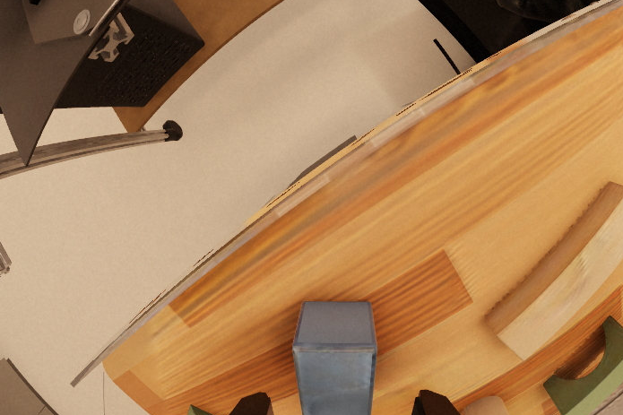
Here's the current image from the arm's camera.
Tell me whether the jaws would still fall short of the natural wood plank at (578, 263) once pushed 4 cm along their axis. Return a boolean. False
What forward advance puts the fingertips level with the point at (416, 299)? ~3.1 cm.
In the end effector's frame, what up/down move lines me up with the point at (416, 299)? Up 3.1 cm.
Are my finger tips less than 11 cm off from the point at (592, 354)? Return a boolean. False
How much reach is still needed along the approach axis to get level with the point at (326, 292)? ~3.1 cm.
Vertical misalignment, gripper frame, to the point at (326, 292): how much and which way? Up 3.5 cm.
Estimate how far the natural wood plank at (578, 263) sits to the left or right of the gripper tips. Right 9.8 cm.
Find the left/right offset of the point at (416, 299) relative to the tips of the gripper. Right 3.0 cm.
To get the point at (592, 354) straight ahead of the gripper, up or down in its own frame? Down.
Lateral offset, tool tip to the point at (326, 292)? Left 0.6 cm.
